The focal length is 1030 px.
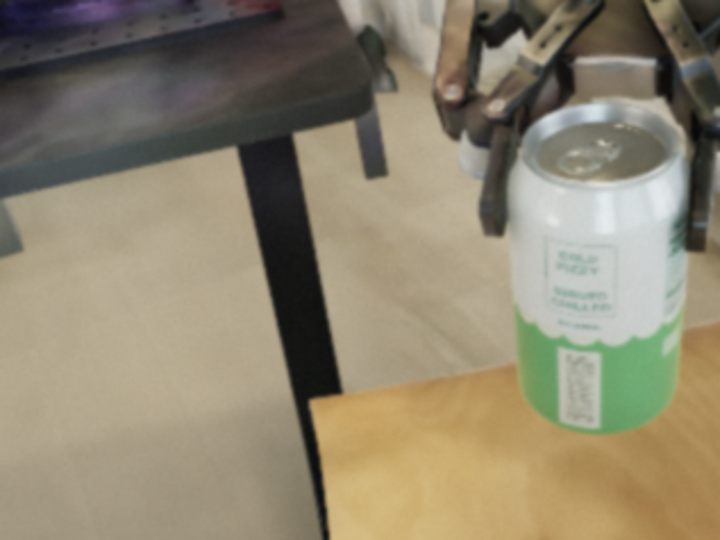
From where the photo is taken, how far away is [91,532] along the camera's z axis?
1.398 meters

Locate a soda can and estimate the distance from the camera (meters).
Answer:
(609,239), 0.345 meters

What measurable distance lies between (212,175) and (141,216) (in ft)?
0.649

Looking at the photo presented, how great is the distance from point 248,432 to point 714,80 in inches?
48.55

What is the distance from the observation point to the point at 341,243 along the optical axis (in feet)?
6.394

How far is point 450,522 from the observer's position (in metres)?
0.506

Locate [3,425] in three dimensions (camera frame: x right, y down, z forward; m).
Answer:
(-0.558, 0.245, 1.635)

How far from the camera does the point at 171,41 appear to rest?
30.26 inches

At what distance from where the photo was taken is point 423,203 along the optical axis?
2.034 meters

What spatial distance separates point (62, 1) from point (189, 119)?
0.208 m

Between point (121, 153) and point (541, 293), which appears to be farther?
point (121, 153)

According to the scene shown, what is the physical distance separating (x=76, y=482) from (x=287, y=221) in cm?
68.6

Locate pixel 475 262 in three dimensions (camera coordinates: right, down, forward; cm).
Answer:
(20.5, -1.3, 182.1)

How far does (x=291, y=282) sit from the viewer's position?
1.043 metres

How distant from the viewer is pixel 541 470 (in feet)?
1.722

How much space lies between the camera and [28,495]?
148.3 centimetres
